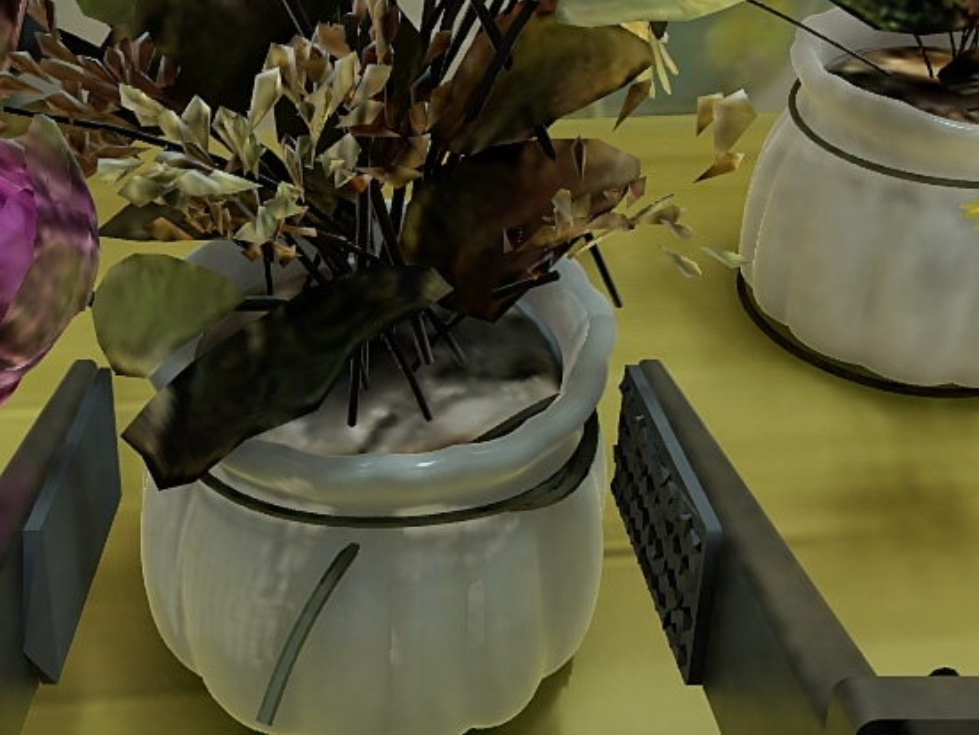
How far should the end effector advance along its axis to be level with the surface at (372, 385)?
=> 0.3 in
